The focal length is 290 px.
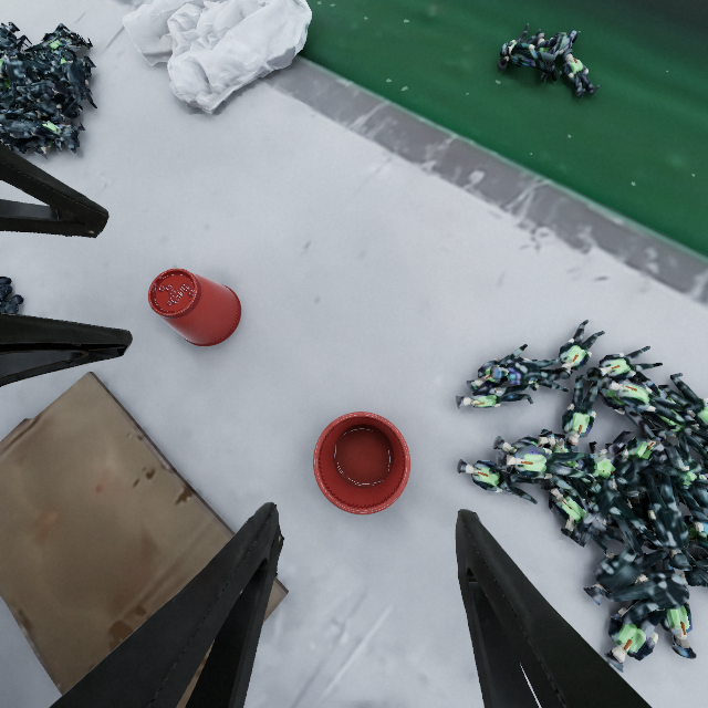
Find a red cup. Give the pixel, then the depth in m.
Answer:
(346, 470), 0.132 m

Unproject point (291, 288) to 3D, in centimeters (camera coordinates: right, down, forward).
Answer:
(-3.7, -3.8, 16.8)

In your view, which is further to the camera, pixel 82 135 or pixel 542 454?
pixel 82 135

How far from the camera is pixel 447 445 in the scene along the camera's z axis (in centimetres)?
14.3

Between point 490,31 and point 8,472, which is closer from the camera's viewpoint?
point 8,472

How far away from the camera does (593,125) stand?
7.19 inches

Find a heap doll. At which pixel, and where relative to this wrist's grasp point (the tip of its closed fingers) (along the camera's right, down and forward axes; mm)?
(513,370), offset (68, -46, 36)

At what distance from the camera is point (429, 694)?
123mm

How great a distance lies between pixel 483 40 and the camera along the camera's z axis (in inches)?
8.05

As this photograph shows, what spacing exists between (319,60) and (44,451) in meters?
0.309

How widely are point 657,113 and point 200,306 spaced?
298mm

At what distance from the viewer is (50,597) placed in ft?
0.456

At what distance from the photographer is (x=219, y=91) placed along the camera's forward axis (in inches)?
7.74

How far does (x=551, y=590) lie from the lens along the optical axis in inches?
5.01

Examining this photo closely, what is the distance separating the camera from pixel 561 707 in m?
0.042

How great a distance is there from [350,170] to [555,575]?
0.240 metres

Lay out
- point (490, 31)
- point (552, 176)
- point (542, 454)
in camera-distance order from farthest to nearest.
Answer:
point (490, 31) → point (552, 176) → point (542, 454)

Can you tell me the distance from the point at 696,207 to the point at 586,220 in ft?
0.214

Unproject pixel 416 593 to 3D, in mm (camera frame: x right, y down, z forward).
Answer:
(28, 109, 131)
